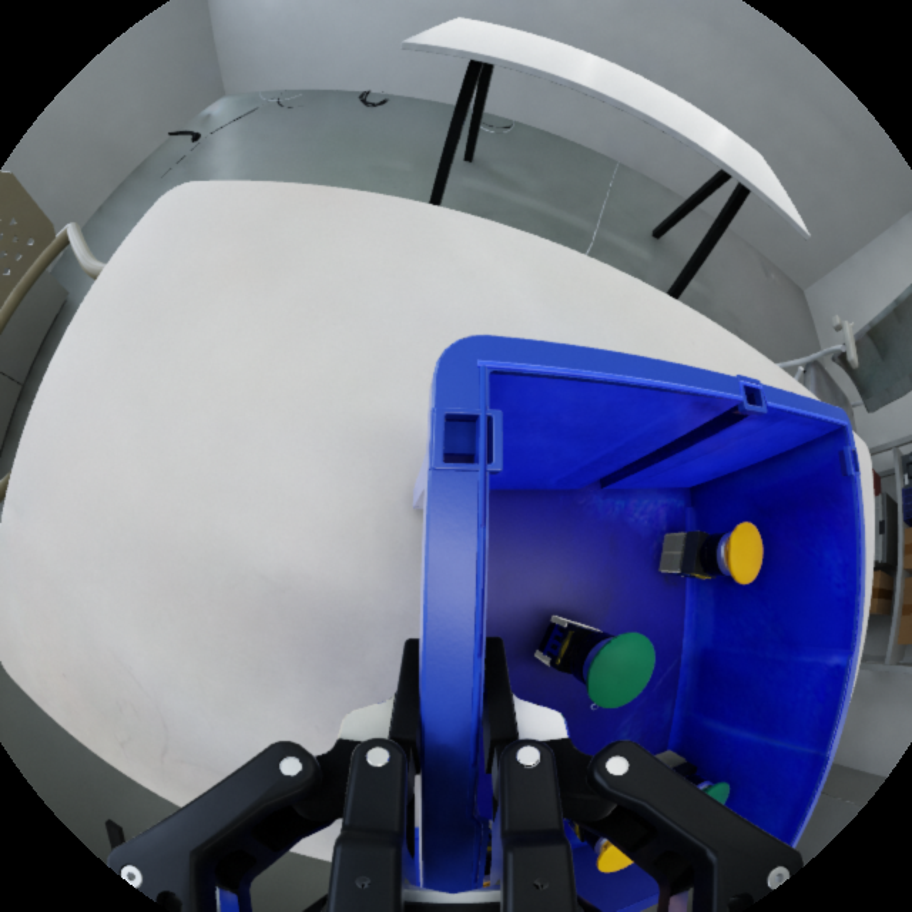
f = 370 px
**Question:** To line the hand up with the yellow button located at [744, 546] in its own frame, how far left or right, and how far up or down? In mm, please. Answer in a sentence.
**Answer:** It's 178mm right and 11mm down.

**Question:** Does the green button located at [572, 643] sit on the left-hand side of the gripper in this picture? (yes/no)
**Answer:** no

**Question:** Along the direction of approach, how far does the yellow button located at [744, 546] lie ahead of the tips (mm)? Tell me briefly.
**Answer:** Estimated 70mm.

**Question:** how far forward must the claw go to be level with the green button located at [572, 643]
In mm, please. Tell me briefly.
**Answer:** 65mm more.

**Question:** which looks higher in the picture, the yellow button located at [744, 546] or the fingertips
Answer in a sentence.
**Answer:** The yellow button located at [744, 546] is higher in the picture.

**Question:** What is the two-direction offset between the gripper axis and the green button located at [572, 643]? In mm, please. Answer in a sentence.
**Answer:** You'd move 66mm right and 63mm down.

